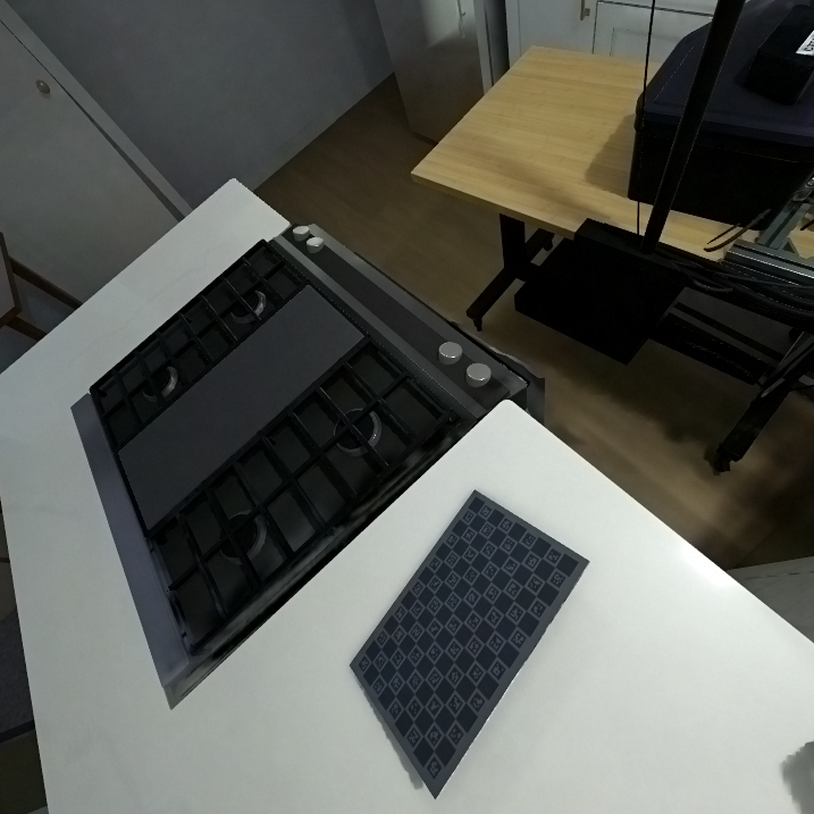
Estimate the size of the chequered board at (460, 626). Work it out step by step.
Physical span ≈ 30.2 cm
Opposite edges: (392, 732), (528, 523)
Span in the image = √((528 - 392)² + (732 - 523)²) = 249 px
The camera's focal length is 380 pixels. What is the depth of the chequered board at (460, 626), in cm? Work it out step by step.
Depth = focal length × physical span / span in the image = 380 × 30.2 / 249 = 46.1 cm
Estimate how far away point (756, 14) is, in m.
0.745
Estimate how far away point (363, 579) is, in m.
0.569
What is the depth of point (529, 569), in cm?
46.5
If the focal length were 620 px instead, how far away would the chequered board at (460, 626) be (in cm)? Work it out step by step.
Depth = focal length × physical span / span in the image = 620 × 30.2 / 249 = 75.2 cm
